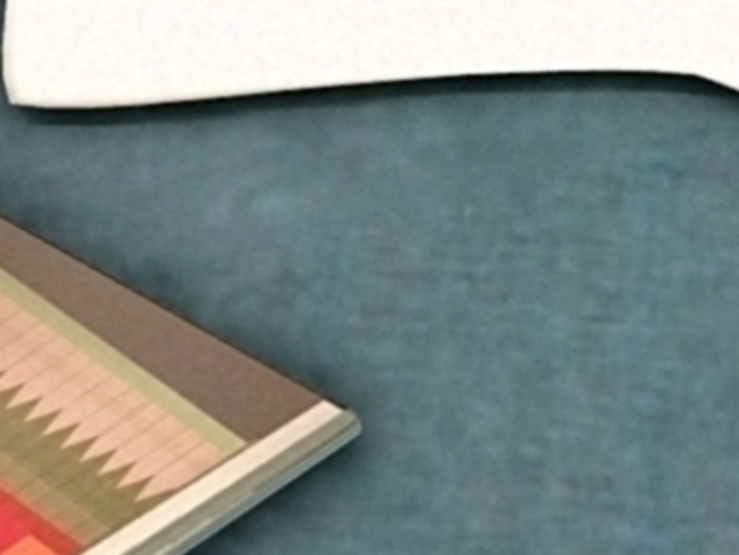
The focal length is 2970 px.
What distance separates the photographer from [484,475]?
0.686 m

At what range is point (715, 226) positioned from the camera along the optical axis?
2.276 feet

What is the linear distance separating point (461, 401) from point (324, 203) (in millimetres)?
56

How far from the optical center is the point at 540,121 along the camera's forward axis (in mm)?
699

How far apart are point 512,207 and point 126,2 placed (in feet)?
0.334

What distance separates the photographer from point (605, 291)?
69.2 centimetres

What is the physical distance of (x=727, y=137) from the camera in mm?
697

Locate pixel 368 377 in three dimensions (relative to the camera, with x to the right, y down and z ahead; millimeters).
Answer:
(0, 23, 690)

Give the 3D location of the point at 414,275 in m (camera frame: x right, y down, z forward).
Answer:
(0.010, 0.000, 0.694)

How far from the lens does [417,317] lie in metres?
0.692

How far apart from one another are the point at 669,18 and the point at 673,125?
0.090 ft

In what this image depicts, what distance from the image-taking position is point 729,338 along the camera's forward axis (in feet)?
2.263

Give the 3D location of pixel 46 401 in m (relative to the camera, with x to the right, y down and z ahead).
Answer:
(-0.072, 0.028, 0.668)

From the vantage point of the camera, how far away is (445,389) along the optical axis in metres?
0.689

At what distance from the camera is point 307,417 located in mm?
666
